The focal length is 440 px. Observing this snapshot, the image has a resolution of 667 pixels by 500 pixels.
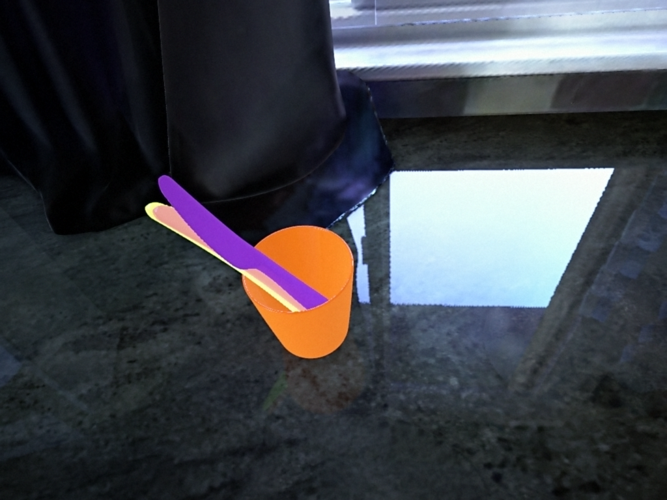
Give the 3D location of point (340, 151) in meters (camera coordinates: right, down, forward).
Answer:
(0.008, -0.108, 0.478)

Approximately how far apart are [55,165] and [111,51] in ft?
0.495

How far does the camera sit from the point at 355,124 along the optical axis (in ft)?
1.582

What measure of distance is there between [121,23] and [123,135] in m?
0.144

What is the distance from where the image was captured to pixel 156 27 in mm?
377

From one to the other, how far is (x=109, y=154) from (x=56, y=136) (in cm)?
7.2

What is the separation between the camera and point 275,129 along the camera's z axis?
0.391 meters

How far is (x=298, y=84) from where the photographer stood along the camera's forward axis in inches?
14.28

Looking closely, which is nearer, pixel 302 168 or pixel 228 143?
pixel 228 143

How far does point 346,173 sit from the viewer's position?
472 millimetres

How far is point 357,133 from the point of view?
1.582 ft

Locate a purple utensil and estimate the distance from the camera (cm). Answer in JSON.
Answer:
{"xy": [203, 229], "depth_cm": 26.3}

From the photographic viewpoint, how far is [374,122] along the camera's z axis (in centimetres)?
49.0

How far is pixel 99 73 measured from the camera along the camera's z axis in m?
0.470

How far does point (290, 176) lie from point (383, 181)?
4.12 inches

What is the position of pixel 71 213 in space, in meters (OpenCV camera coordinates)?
(-0.283, -0.039, 0.473)

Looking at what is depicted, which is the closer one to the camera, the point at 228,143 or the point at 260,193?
the point at 228,143

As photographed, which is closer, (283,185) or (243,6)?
(243,6)
